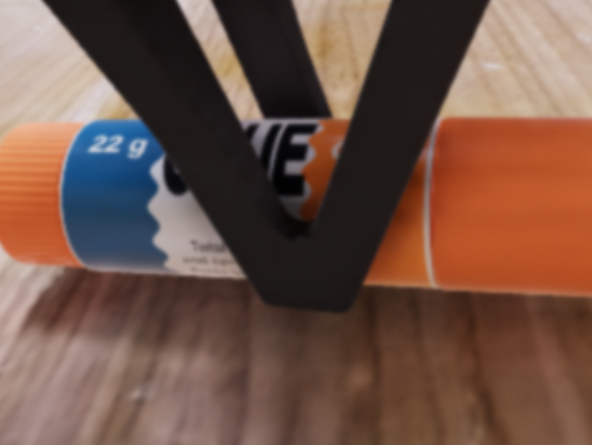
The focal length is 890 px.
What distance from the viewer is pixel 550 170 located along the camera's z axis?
0.124m

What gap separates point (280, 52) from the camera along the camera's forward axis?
0.498 ft

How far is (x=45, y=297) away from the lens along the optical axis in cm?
16.4

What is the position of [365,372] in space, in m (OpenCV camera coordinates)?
(0.011, 0.023, 0.136)

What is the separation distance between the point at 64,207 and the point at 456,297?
67 millimetres

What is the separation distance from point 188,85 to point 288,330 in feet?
0.160

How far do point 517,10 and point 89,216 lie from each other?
198 mm

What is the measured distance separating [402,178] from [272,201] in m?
0.022

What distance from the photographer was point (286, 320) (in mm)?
150

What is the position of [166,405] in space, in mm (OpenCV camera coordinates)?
(-19, 27, 134)

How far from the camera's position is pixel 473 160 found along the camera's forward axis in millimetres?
128

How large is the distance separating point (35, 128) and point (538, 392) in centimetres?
9.4

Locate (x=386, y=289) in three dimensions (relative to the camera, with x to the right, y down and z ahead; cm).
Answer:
(1.6, 1.2, 15.5)

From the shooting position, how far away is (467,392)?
0.425ft

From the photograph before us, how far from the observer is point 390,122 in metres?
0.111

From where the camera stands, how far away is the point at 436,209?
0.128 m

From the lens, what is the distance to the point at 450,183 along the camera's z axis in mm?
128
